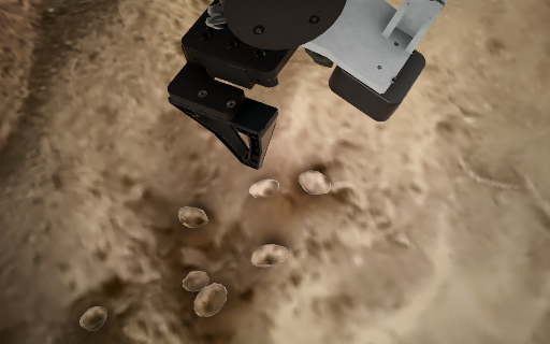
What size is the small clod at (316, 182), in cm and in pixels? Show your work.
Actual size ≈ 2.3 cm
Edge pixels: (299, 182), (329, 182)
Size in pixels = 329 − 299 = 30 px
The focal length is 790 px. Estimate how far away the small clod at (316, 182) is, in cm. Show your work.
Depth = focal length × actual size ÷ size in pixels = 790 × 2.3 ÷ 30 = 60.6 cm
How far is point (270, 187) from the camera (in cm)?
59.8
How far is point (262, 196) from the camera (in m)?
0.600
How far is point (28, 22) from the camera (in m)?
0.657
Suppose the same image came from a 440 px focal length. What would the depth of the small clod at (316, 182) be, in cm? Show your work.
Depth = focal length × actual size ÷ size in pixels = 440 × 2.3 ÷ 30 = 33.7 cm
